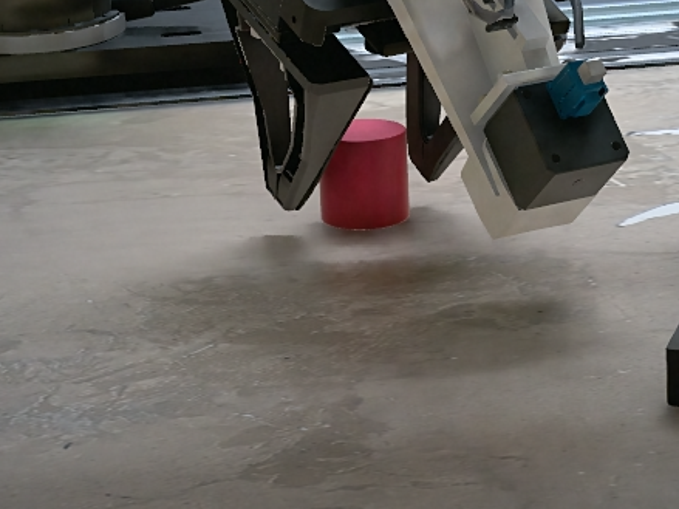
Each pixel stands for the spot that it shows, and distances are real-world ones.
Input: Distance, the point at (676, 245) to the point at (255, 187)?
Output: approx 0.16 meters
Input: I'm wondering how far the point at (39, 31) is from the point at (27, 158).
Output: Close to 0.08 meters.
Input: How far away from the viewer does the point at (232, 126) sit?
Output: Its depth is about 1.38 meters.
